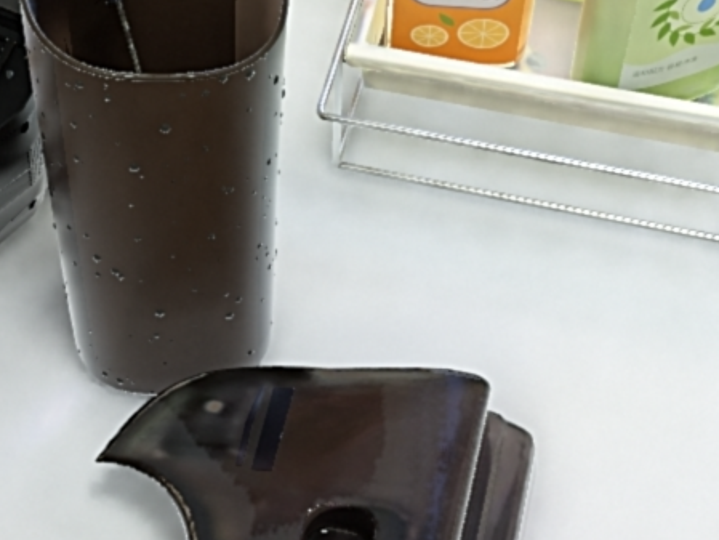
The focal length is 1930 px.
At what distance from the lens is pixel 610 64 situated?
96.5 centimetres

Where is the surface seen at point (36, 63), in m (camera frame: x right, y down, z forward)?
(-0.133, -0.086, 0.797)

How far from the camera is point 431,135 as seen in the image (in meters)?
0.952

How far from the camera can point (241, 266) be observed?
0.901 m

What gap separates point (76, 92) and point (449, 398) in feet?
0.747

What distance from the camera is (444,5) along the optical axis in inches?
38.44

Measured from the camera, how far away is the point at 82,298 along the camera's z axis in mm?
921

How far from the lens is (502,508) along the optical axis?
91.3 centimetres

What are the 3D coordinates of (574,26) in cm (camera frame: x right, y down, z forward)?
(11.0, -12.5, 103.8)

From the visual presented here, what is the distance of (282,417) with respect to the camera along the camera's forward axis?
35.04 inches

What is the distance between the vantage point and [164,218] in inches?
33.57

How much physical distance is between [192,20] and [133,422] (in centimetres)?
19.1

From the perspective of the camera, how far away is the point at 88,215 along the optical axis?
0.856 m

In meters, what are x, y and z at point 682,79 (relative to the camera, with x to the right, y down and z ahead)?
(0.157, -0.093, 0.987)
